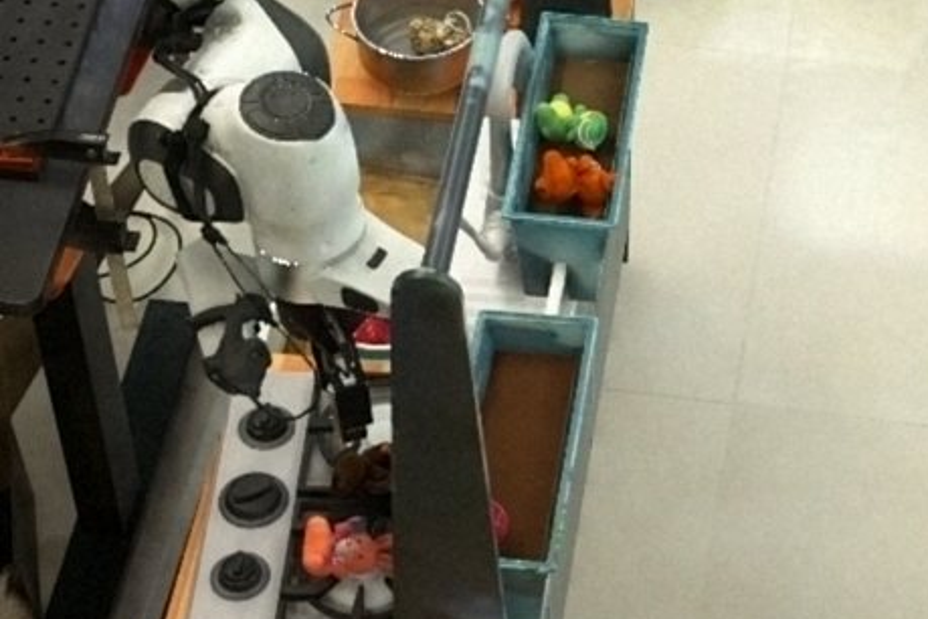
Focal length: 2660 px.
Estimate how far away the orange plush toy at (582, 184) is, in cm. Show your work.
True span ≈ 6.1 cm
Opposite edges: (544, 169), (608, 194)
Span in the image = √((608 - 544)² + (194 - 169)²) = 69 px
Depth = focal length × true span / span in the image = 2660 × 6.1 / 69 = 235.2 cm
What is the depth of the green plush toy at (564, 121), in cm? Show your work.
True span ≈ 6.7 cm
Opposite edges: (536, 107), (602, 140)
Span in the image = √((602 - 536)² + (140 - 107)²) = 74 px
Depth = focal length × true span / span in the image = 2660 × 6.7 / 74 = 240.8 cm
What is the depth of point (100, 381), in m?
2.752
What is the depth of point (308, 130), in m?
1.930
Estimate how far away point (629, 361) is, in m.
3.175
